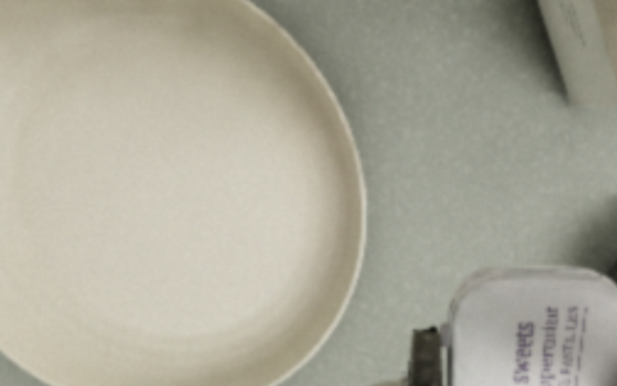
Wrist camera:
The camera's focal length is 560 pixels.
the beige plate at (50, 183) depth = 0.366 metres
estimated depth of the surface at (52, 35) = 0.347 metres
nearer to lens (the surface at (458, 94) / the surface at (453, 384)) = the surface at (453, 384)
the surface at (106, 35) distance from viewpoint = 0.343 metres
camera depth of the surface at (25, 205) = 0.372 metres
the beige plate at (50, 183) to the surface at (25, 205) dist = 0.022 metres
